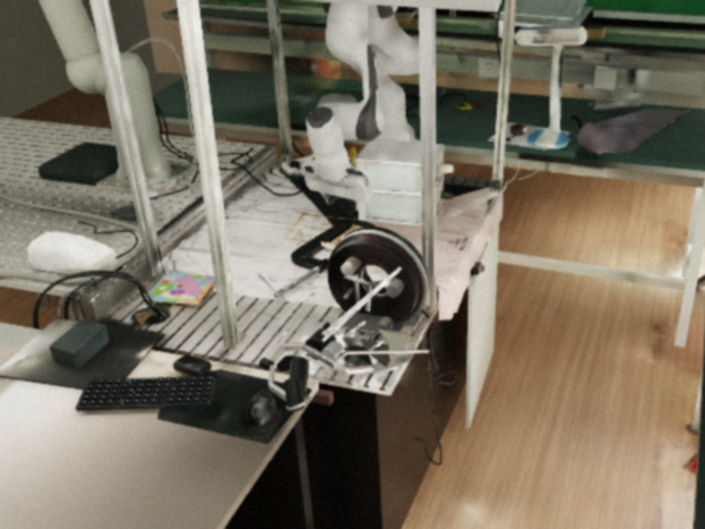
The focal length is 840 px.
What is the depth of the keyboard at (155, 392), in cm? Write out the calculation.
Actual span ≈ 28.0 cm
Edges: (80, 395), (213, 391)
Span in the image = √((213 - 80)² + (395 - 391)²) = 133 px
Distance = focal length · actual span / span in the image = 840 · 28.0 / 133 = 176.8 cm
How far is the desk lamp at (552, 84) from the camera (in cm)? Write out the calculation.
Actual span ≈ 41.6 cm
Edges: (551, 26), (555, 148)
Span in the image = √((555 - 551)² + (148 - 26)²) = 122 px
Distance = focal length · actual span / span in the image = 840 · 41.6 / 122 = 286.4 cm
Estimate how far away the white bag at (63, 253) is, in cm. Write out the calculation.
Actual span ≈ 21.5 cm
Edges: (28, 253), (117, 253)
Span in the image = 117 - 28 = 89 px
Distance = focal length · actual span / span in the image = 840 · 21.5 / 89 = 202.9 cm
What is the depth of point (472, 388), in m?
2.68
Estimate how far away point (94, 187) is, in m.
2.62
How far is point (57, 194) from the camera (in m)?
2.58
